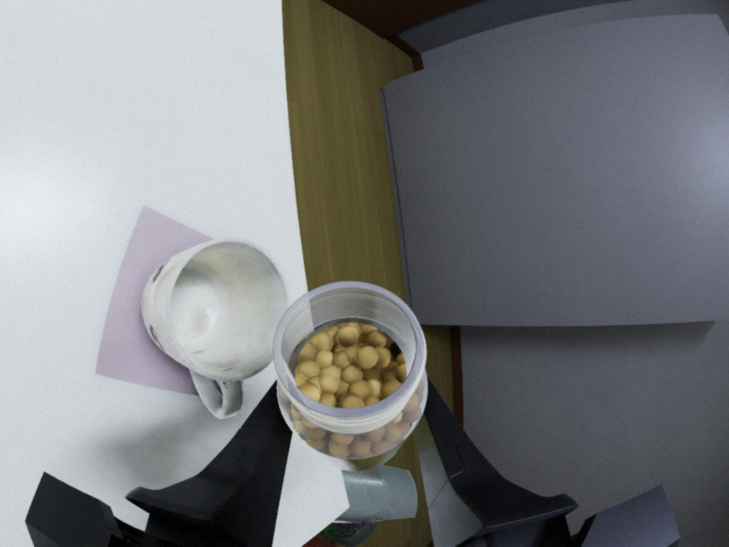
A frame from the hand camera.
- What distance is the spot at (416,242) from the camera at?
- 173.8 cm
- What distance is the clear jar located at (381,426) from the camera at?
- 7.9 cm
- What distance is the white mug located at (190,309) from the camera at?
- 21.2 cm
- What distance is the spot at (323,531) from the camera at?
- 121.5 cm
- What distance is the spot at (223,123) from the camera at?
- 24.1 cm
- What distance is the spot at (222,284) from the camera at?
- 22.6 cm
